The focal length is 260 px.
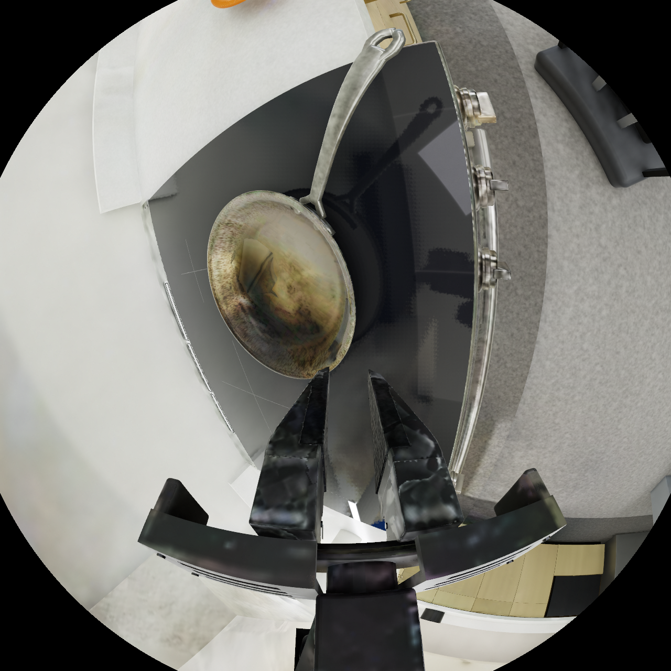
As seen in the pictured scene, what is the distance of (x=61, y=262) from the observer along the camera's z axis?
0.909ft

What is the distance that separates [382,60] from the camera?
0.250 feet

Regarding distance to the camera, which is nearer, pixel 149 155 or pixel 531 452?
pixel 149 155

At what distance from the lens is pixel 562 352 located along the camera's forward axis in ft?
2.671

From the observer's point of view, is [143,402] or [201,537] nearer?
[201,537]

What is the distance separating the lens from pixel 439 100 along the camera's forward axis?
0.117 meters

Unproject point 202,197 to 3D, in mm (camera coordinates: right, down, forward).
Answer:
(-184, -191, 285)

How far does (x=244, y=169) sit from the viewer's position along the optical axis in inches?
9.10

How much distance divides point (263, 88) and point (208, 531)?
0.341m

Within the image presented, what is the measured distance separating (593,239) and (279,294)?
1.122m

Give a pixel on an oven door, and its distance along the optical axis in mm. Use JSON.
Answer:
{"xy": [467, 437], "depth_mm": 459}

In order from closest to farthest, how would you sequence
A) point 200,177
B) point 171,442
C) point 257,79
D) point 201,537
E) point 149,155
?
point 201,537 < point 257,79 < point 200,177 < point 149,155 < point 171,442

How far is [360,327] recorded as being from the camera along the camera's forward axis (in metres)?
0.253

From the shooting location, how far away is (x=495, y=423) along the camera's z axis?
1159 mm

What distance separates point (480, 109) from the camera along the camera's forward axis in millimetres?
135

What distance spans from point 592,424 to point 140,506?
192.9cm

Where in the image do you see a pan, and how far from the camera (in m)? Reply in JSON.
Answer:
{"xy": [294, 281], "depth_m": 0.267}

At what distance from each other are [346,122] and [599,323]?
1237mm

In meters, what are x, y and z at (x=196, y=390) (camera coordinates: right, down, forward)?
(-0.371, 0.148, 0.602)
